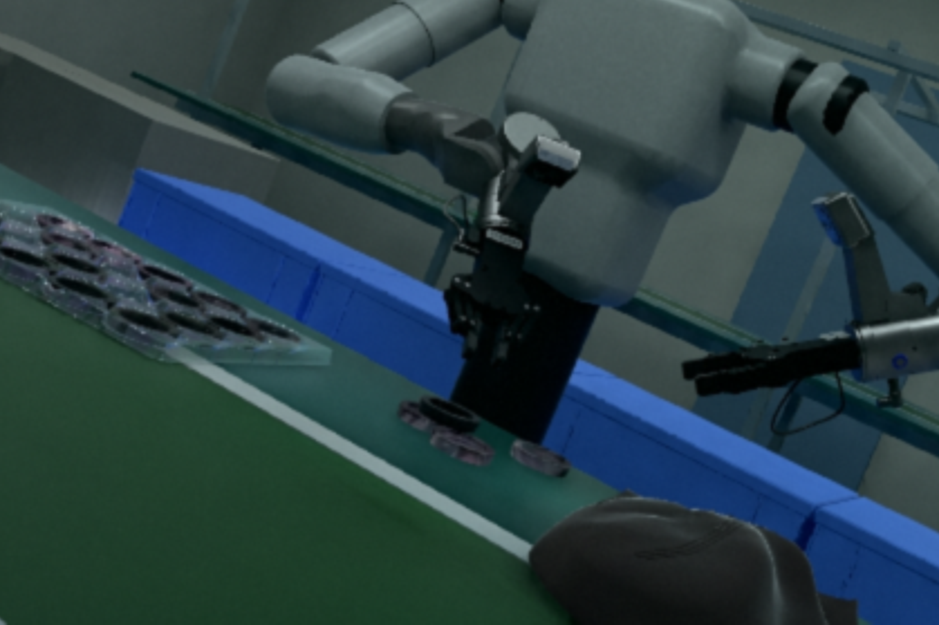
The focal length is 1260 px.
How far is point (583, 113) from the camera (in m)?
1.46
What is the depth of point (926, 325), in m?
1.11
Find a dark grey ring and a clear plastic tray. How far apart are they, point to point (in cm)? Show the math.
Dark grey ring: at (471, 420), depth: about 109.2 cm
Clear plastic tray: at (222, 350), depth: about 101.7 cm
Difference in the image plane: about 20.5 cm
Depth difference = 109.2 - 101.7 = 7.5 cm
Distance = sqrt(difference in the image plane^2 + depth difference^2) = sqrt(20.5^2 + 7.5^2) = 21.8 cm
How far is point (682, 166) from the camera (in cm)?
143.9
